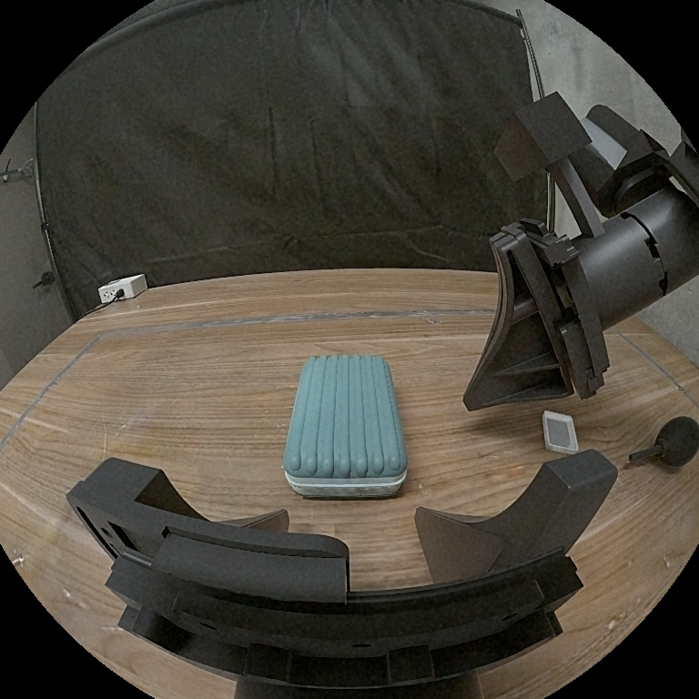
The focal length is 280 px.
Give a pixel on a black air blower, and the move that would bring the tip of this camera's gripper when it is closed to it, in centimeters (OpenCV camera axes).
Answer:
[633, 455], offset (24.2, -0.4, -0.5)

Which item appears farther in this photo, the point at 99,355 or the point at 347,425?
the point at 99,355

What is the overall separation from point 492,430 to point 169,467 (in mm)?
277

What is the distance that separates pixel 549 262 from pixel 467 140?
0.69m

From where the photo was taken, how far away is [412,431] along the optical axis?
0.22 m

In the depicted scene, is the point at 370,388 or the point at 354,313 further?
the point at 354,313

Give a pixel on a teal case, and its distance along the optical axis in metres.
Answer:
(350, 437), 0.159 metres

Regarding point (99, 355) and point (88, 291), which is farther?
point (88, 291)

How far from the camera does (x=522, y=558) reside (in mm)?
45

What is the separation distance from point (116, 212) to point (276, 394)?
28.47 inches

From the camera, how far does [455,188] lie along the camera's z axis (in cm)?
58.6

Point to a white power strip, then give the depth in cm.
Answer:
(135, 284), 55.4 cm

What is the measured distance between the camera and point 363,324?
1.264 feet

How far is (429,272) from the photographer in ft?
2.02

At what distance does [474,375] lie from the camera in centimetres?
17.7

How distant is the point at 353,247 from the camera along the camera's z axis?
0.63m

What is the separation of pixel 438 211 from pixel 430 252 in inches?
4.38

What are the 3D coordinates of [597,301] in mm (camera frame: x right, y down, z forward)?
(124, -24, 97)

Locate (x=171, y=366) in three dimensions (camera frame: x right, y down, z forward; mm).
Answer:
(-227, 22, 301)

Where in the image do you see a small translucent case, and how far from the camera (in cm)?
[562, 426], 19.6 cm

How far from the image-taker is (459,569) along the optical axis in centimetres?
7.4
